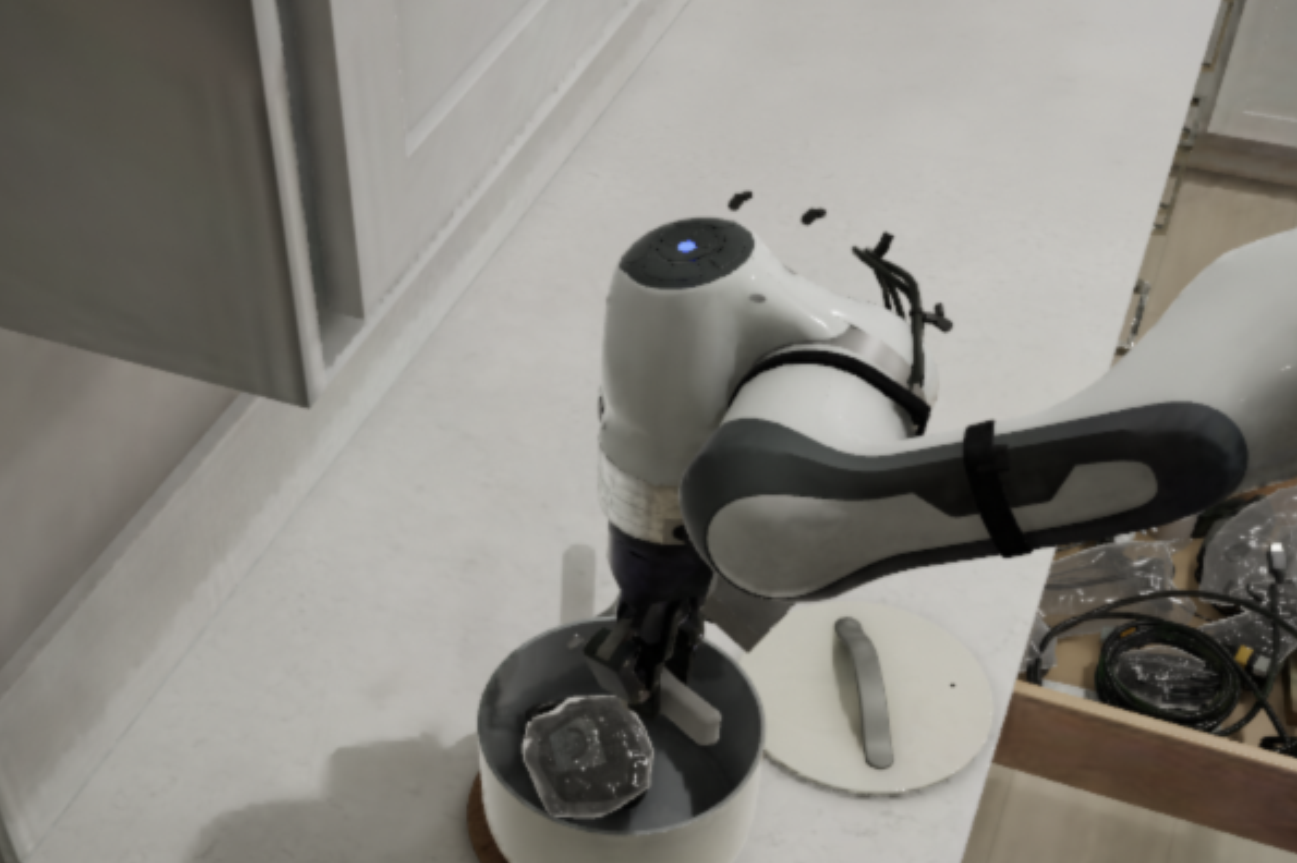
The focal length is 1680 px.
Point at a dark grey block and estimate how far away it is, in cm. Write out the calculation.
Location: (574, 763)
Edge pixels: (525, 763), (653, 750)
Span in the image = √((653 - 525)² + (763 - 750)²) = 129 px
True span ≈ 9.3 cm
Distance from the camera = focal length × true span / span in the image = 1680 × 9.3 / 129 = 121.1 cm
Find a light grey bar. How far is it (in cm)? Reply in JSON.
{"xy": [702, 728], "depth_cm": 109.1}
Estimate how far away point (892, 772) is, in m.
1.270
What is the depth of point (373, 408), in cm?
161.0
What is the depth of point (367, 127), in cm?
76.5
